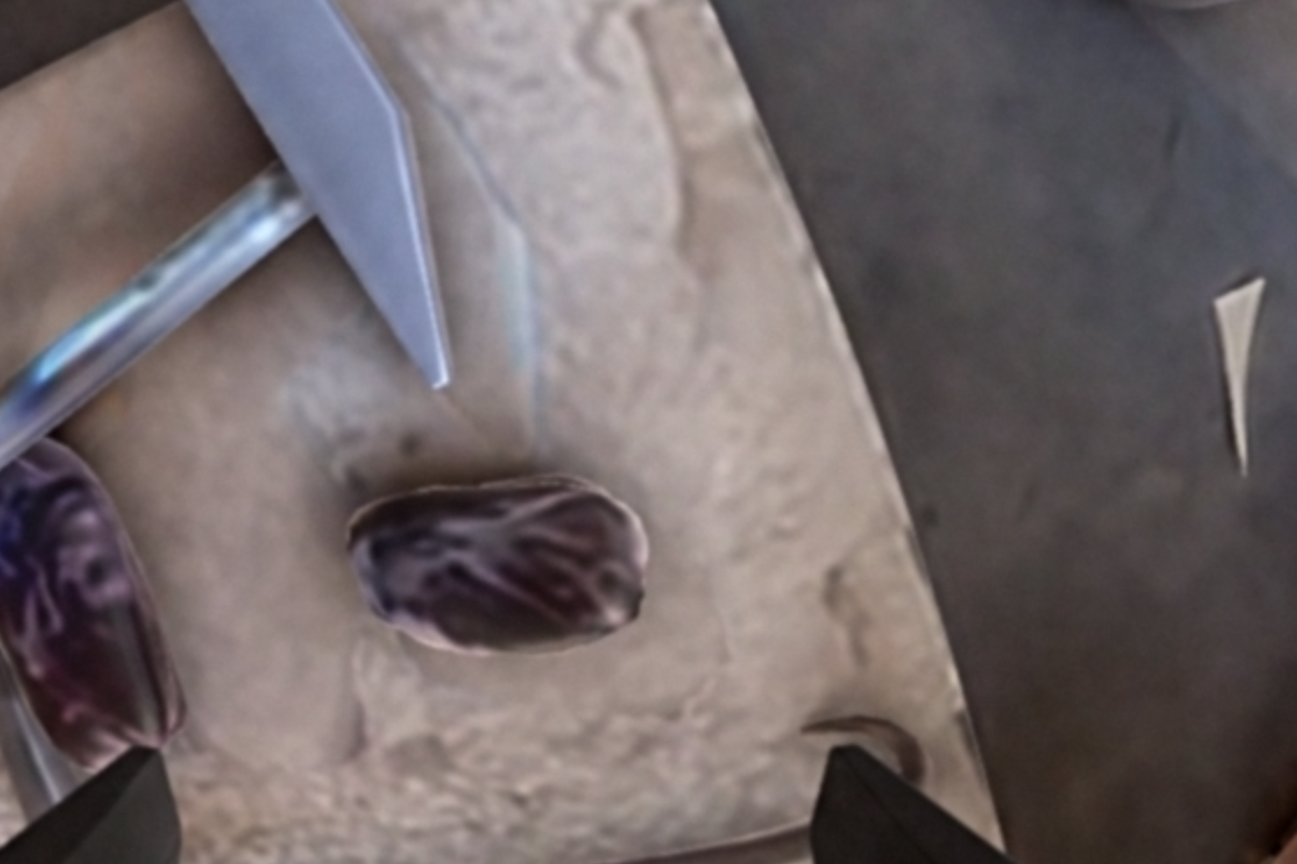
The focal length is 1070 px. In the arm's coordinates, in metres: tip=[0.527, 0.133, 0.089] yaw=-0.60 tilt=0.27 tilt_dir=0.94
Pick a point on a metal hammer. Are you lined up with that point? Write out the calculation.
Metal hammer: pixel (254, 33)
Going straight down, the gripper lands at: (491, 558)
Error right in the image ≈ -0.039 m
Error up in the image ≈ 0.089 m
Image right, in the arm's axes = (cos(yaw), sin(yaw)) = (cos(-0.60), sin(-0.60)) = (0.825, -0.565)
Image up, in the arm's axes = (-sin(yaw), cos(yaw)) = (0.565, 0.825)
Move = error right × image right + error up × image up = -0.039 × (0.825, -0.565) + 0.089 × (0.565, 0.825) = (0.018, 0.095) m
Goal = tip + move = (0.527, 0.133) + (0.018, 0.095) = (0.545, 0.228) m
Length of the move = √(0.018² + 0.095²) = 0.097 m
Lined up (within 0.02 m)? 0.097 ≥ 0.02, so no
